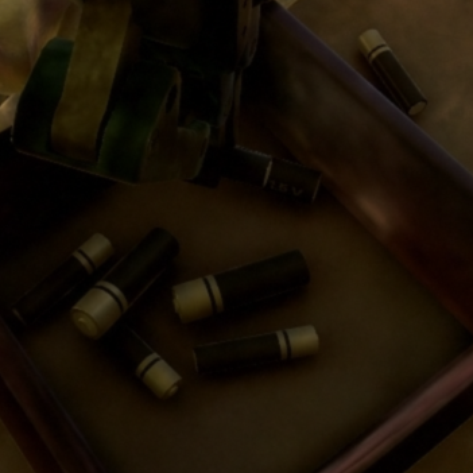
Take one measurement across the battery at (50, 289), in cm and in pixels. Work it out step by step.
True span: about 4.5 cm
Opposite edges: (17, 317), (109, 240)
Span in the image = sqrt((109 - 17)^2 + (317 - 240)^2) = 120 px
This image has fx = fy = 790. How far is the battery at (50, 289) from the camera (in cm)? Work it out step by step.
Distance = focal length * true span / span in the image = 790 * 4.5 / 120 = 29.6 cm
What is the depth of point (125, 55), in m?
0.145
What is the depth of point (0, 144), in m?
0.281
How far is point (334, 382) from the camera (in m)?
0.279
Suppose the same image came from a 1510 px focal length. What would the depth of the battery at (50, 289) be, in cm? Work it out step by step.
Distance = focal length * true span / span in the image = 1510 * 4.5 / 120 = 56.6 cm
